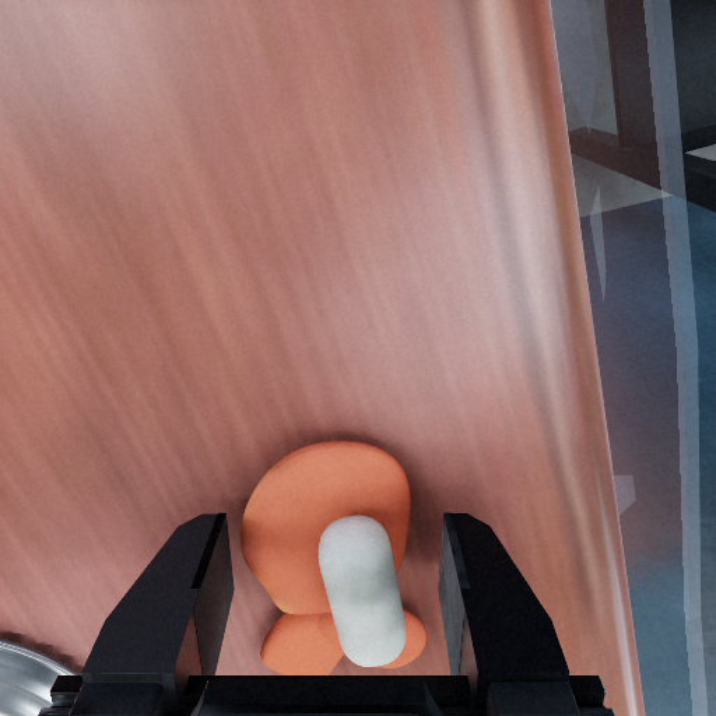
**Estimate, in the real 3D scene, the distance from the spot at pixel x=225, y=24 to the orange toy near x=351, y=544. Tell me briefly.**
About 103 millimeters.

**Estimate, in the real 3D scene, the distance from the spot at pixel x=581, y=336 to the spot at pixel x=99, y=27. Tell me briefly.**
About 112 millimeters.

**Estimate, in the real 3D scene, the distance from the spot at pixel x=209, y=372 to the spot at pixel x=309, y=439. Tell me briefly.**
About 28 millimeters.

**Estimate, in the real 3D scene, the distance from the spot at pixel x=4, y=340 to the spot at pixel x=550, y=196. Tell me briefly.**
About 119 millimeters.

**The spot at pixel x=99, y=27 nearer to the lens than the orange toy near x=351, y=544? (Y/N)**
Y

**For this image, determine the depth of the spot at pixel x=581, y=336. Tell me briefly.**
140 millimeters, roughly.

**What's farther from the viewpoint: the spot at pixel x=550, y=196 or the spot at pixel x=309, y=439? Answer in a sentence.**
That would be the spot at pixel x=309, y=439.

